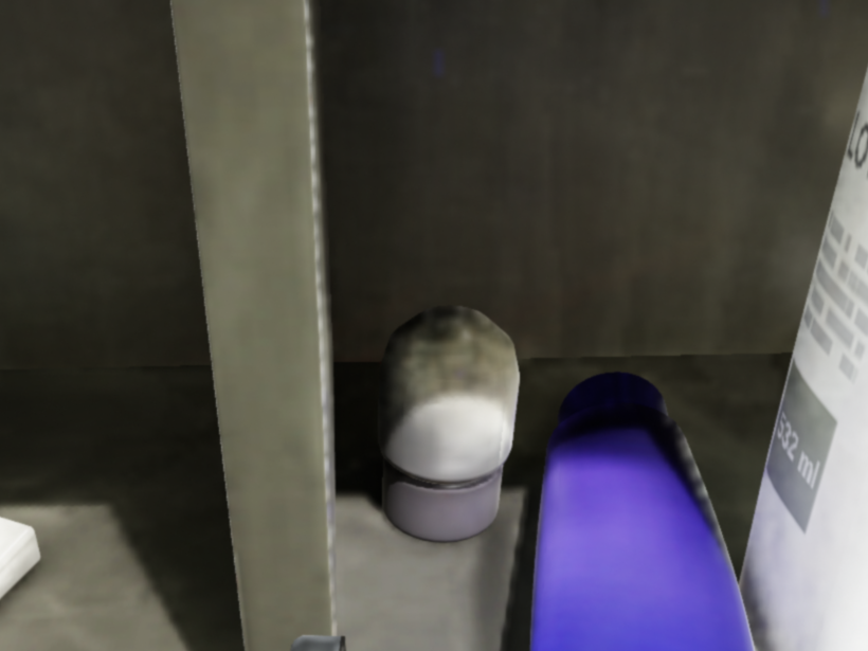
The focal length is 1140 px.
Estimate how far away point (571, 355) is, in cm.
45.1
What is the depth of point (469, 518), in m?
0.36
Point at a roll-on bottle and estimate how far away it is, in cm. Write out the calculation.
Pixel: (451, 488)
Endpoints: (443, 543), (451, 304)
Size in pixels = sqrt((451 - 443)^2 + (543 - 304)^2) = 239 px
Physical size: about 7.5 cm
Distance = focal length * physical size / size in pixels = 1140 * 7.5 / 239 = 35.8 cm
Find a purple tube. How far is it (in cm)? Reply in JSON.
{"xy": [652, 574], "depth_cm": 30.1}
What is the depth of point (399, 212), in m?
0.41
